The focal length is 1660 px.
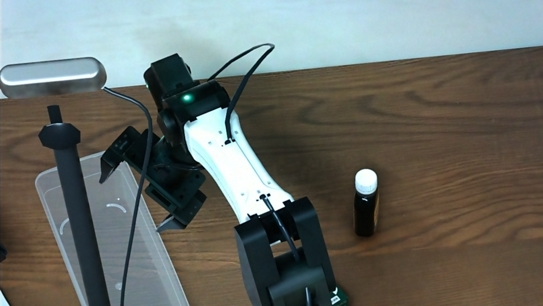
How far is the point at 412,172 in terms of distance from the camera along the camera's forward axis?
2.431 m

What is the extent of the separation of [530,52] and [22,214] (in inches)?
31.92

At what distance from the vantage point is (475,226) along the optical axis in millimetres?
2367

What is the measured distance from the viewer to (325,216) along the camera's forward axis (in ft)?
7.842

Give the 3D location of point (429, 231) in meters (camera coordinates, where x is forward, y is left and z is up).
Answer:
(2.365, -0.224, -0.112)

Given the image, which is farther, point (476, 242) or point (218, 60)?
point (218, 60)

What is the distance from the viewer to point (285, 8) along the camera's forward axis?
8.038 feet

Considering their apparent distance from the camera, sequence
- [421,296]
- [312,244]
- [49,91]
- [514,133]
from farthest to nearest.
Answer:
1. [514,133]
2. [421,296]
3. [312,244]
4. [49,91]

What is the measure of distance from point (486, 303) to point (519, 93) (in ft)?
1.244

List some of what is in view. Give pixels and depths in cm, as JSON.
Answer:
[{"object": "dark bottle", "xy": [361, 222], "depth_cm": 233.1}]

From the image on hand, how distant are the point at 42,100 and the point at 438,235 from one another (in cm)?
64.7

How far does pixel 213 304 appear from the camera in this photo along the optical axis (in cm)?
230.7

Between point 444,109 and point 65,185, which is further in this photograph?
point 444,109

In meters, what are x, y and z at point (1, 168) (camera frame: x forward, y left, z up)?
(2.470, 0.400, -0.023)

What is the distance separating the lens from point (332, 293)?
227.8 cm

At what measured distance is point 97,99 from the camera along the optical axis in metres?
2.543

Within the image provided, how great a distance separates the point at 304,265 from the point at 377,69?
0.737 meters

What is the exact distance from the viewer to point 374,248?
92.60 inches
